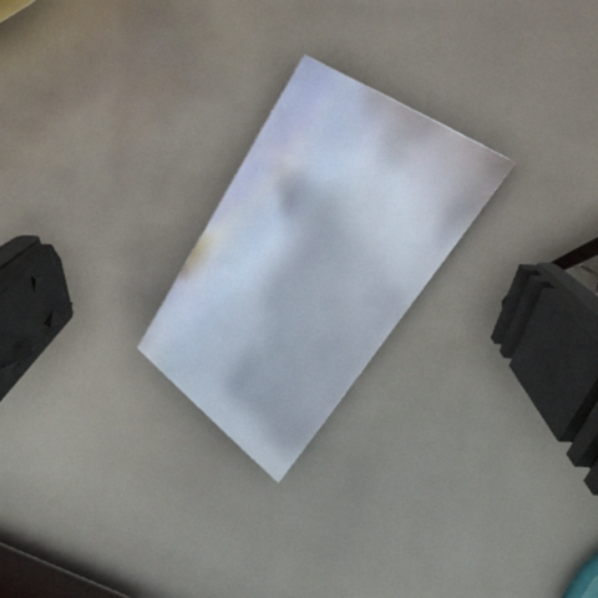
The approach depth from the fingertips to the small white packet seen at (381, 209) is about 1.6 cm.
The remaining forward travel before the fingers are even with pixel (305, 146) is 2.1 cm.
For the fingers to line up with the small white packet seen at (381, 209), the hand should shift 1.8 cm to the right.
